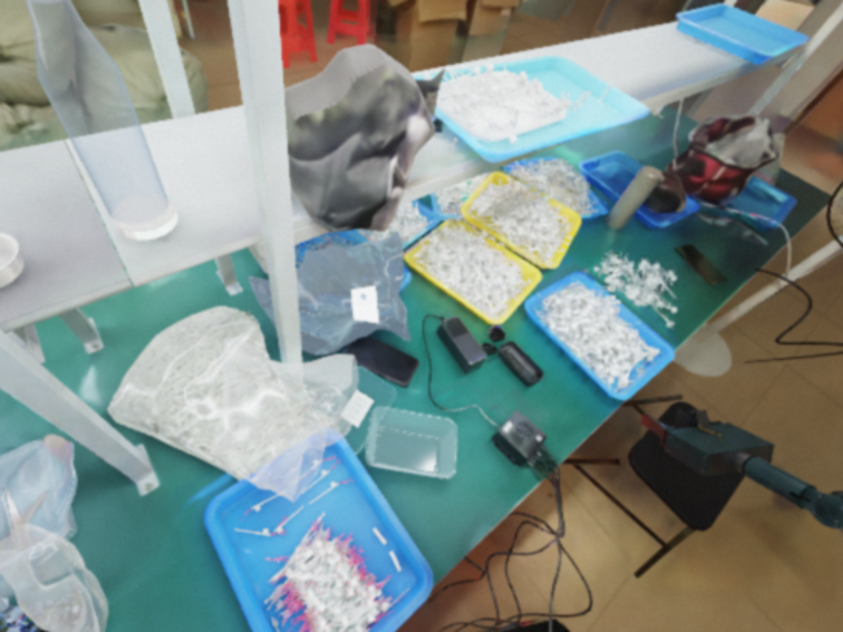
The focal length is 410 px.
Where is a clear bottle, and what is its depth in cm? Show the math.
Pixel: (98, 122)
Edges: (65, 129), (129, 95)
Apparent size = √((129 - 65)² + (129 - 95)²) = 72 px
Real size ≈ 6.8 cm
Distance = focal length · real size / apparent size = 410 · 6.8 / 72 = 38.7 cm
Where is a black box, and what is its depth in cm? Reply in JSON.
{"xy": [523, 438], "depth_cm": 81.6}
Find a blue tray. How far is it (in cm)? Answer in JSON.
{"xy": [240, 563], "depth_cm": 66.3}
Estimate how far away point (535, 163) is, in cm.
149.2
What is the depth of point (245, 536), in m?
0.686
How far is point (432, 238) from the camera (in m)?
1.148
